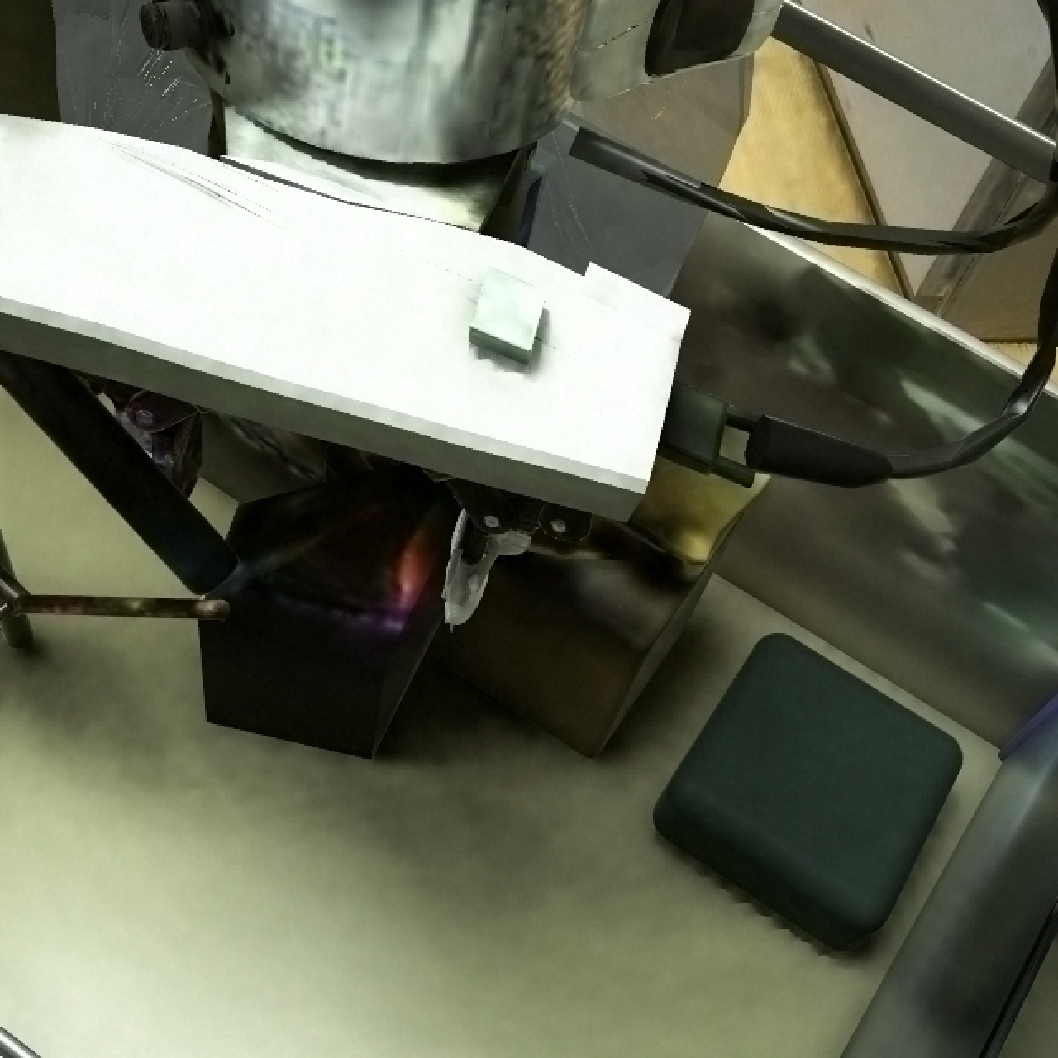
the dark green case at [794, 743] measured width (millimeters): 85
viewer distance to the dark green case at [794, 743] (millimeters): 488
